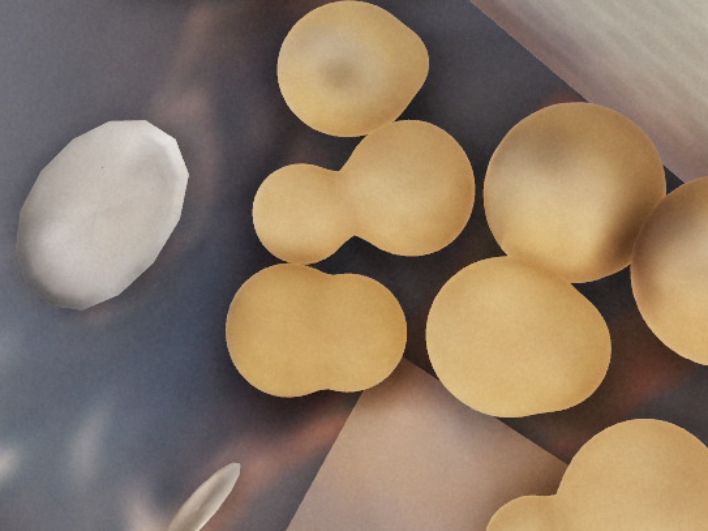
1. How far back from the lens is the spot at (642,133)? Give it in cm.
47
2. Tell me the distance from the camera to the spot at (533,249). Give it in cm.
47
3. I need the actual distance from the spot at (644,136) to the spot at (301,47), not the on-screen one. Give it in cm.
6
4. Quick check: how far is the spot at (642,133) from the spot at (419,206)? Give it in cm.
4
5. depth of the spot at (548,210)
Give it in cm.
46
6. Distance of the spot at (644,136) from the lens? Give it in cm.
47
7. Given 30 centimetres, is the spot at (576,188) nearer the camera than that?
no
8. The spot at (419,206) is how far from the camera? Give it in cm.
47
